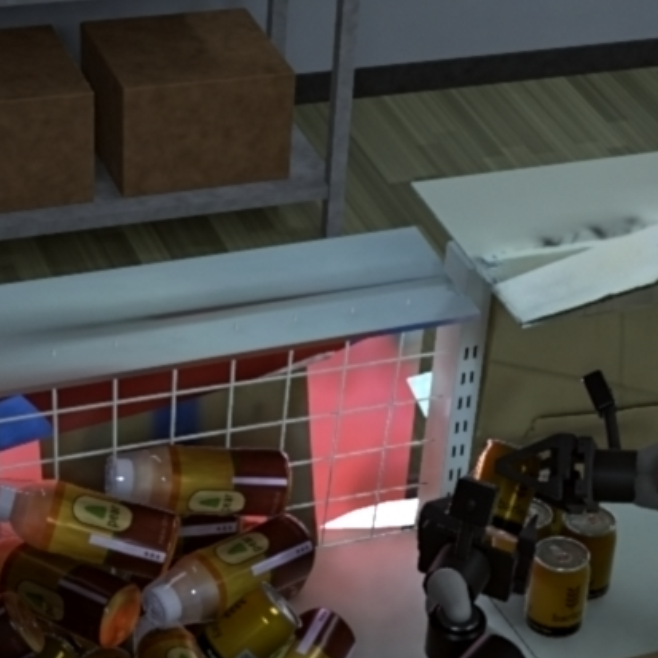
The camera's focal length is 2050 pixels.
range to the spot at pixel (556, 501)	7.1 ft
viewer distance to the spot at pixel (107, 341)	6.8 ft
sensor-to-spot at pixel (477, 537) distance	6.8 ft
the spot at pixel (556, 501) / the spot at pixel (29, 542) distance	1.8 ft
